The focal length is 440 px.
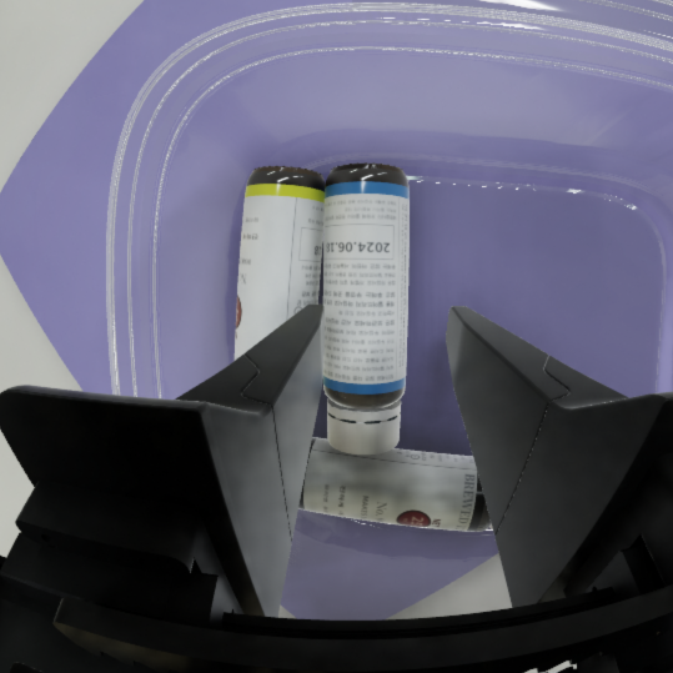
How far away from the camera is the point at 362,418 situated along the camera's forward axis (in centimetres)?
11.8

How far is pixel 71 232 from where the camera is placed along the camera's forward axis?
15.6 centimetres

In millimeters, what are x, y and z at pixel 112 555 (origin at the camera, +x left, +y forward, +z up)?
(25, 41, -25)

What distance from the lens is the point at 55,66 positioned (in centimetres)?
15.1

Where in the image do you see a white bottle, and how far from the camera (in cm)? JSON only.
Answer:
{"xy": [382, 227], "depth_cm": 10.9}

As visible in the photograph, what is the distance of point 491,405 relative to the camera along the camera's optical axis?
8.3 cm

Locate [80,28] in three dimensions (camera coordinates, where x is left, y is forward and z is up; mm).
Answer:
(125, 146, 142)

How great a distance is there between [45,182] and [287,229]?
0.13m

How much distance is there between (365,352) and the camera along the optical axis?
0.11 m

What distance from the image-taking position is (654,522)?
0.04 metres

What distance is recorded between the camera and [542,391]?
0.211 feet

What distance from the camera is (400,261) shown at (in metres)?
0.11

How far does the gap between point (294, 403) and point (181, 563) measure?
3.9cm

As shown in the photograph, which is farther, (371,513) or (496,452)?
(371,513)

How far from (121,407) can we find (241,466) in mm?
17

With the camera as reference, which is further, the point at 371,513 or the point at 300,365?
the point at 371,513

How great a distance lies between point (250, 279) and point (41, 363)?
13.1cm

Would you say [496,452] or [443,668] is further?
[496,452]
